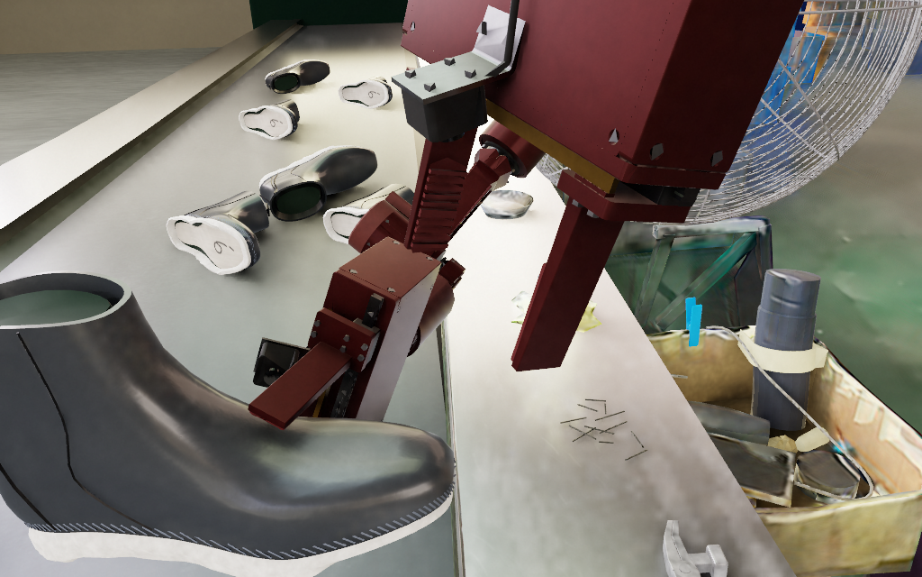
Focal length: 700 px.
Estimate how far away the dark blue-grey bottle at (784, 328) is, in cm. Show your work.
Physical size ≈ 4.5 cm
Endpoints: (783, 350), (786, 312)
Size in pixels = sqrt((786 - 783)^2 + (350 - 312)^2) = 38 px
Depth = focal length * physical size / size in pixels = 700 * 4.5 / 38 = 82.9 cm
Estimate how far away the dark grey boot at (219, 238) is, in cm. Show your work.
Physical size ≈ 14.0 cm
Endpoints: (186, 251), (269, 221)
Size in pixels = sqrt((269 - 186)^2 + (251 - 221)^2) = 88 px
Depth = focal length * physical size / size in pixels = 700 * 14.0 / 88 = 111.4 cm
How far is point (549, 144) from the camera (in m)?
0.238
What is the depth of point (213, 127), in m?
1.954
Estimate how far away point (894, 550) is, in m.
0.675
